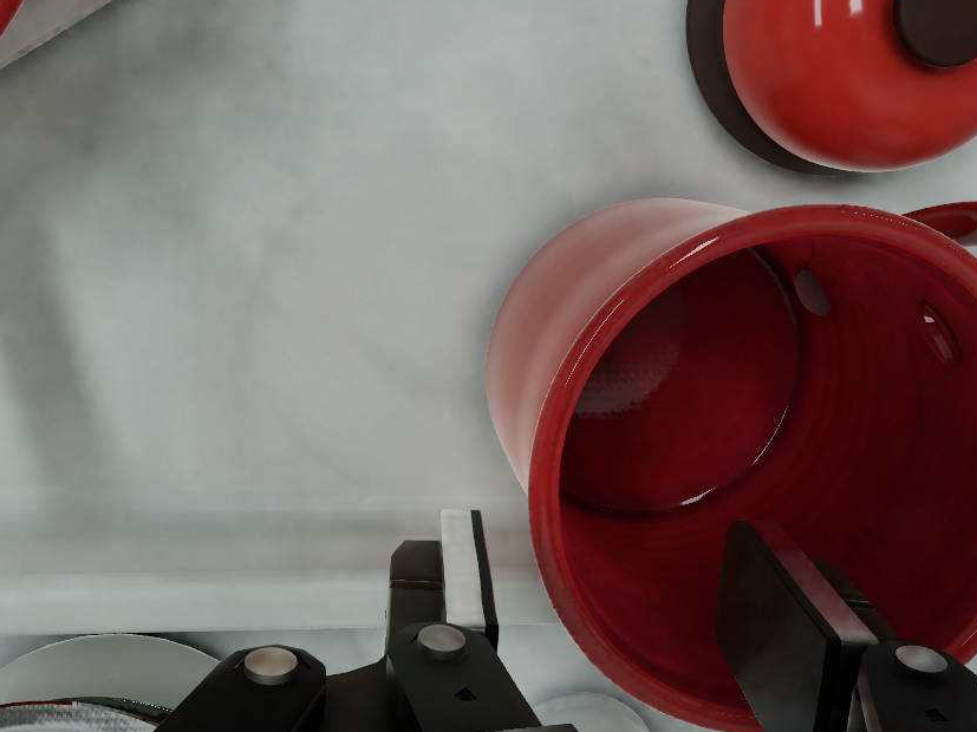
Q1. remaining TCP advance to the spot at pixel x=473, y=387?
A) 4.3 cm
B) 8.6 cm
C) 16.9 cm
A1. B) 8.6 cm

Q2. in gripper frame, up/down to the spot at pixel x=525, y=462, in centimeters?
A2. Up 0.6 cm

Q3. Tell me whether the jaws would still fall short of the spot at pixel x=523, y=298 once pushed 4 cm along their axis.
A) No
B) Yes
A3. B) Yes

